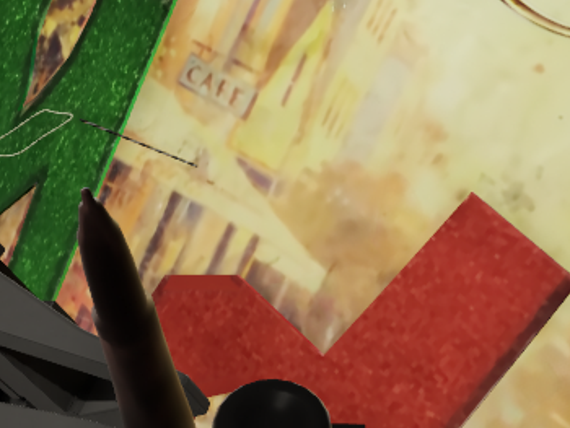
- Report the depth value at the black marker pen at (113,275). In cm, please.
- 15.8 centimetres
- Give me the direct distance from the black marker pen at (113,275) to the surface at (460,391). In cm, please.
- 16.6 centimetres
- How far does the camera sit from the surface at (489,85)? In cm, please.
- 29.2 centimetres
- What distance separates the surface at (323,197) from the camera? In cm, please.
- 32.4 centimetres
